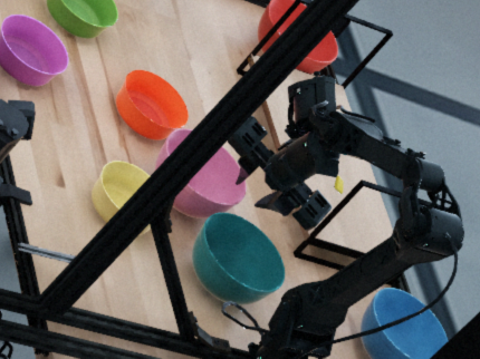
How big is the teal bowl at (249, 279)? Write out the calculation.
Actual span: about 14.0 cm
Edge pixels: (200, 227), (268, 295)
Apparent span = sqrt((268 - 200)^2 + (295 - 227)^2) = 96 px
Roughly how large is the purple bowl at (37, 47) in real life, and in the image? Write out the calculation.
Actual span: about 11.6 cm
Edge pixels: (2, 24), (54, 76)
Apparent span = sqrt((54 - 2)^2 + (76 - 24)^2) = 74 px
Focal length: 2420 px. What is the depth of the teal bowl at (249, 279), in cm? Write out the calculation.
Depth = focal length * actual span / apparent span = 2420 * 14.0 / 96 = 352.9 cm
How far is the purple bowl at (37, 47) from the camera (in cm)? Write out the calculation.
Depth = focal length * actual span / apparent span = 2420 * 11.6 / 74 = 379.4 cm
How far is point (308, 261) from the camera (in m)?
3.767
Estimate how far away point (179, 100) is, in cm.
376.2
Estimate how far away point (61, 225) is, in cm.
344.0
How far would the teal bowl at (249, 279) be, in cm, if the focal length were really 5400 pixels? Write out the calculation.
Depth = focal length * actual span / apparent span = 5400 * 14.0 / 96 = 787.5 cm
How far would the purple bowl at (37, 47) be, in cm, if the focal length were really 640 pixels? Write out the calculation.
Depth = focal length * actual span / apparent span = 640 * 11.6 / 74 = 100.3 cm
